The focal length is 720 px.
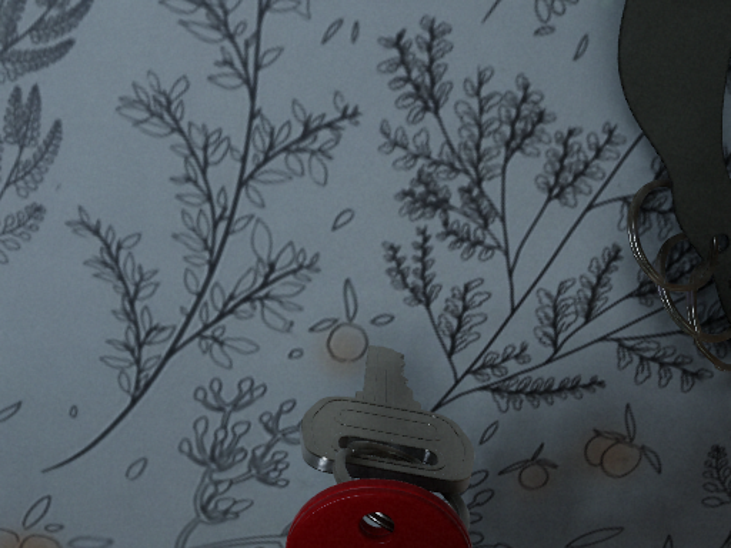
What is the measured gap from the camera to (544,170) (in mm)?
148

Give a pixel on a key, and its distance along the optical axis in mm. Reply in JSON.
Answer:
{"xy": [363, 424], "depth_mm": 105}

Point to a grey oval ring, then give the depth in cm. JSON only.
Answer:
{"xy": [688, 122], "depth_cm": 13.9}

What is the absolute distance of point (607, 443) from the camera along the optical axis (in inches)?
6.52

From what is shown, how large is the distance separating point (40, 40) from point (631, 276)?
0.130 metres

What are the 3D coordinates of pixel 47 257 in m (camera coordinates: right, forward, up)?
(-0.068, 0.153, 0.004)

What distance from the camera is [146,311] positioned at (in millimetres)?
157

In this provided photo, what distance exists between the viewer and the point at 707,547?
174 millimetres

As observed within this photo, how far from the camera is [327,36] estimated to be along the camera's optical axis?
140 millimetres

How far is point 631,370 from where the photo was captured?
160 mm

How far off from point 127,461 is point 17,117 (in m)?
0.080

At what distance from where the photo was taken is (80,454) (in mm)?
167

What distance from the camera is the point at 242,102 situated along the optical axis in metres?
0.144

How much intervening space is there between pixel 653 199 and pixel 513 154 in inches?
1.22

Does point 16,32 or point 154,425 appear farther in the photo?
point 154,425

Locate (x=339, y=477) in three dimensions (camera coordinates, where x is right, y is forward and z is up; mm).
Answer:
(-3, 85, -24)

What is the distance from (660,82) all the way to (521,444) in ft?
0.275

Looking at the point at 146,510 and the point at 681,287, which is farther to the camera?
the point at 146,510
